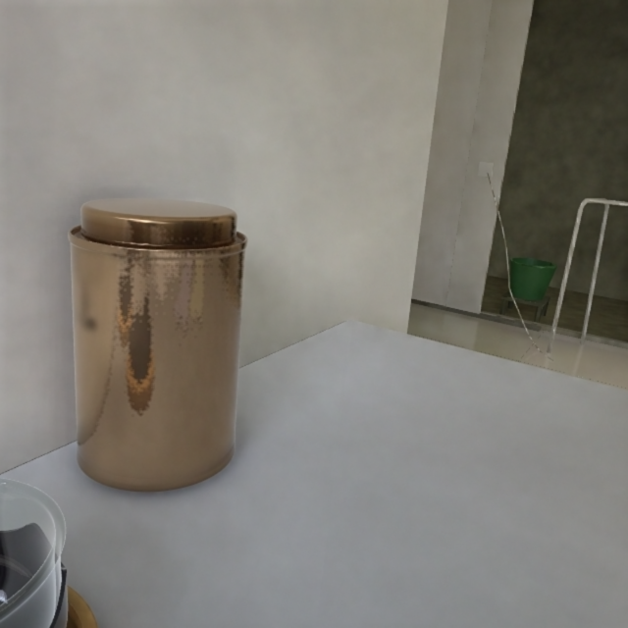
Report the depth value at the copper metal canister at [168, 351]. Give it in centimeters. 27.4
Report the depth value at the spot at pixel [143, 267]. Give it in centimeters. 25.9
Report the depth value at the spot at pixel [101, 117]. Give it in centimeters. 31.0
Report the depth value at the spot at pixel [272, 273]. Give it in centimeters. 47.9
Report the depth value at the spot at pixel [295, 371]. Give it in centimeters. 46.6
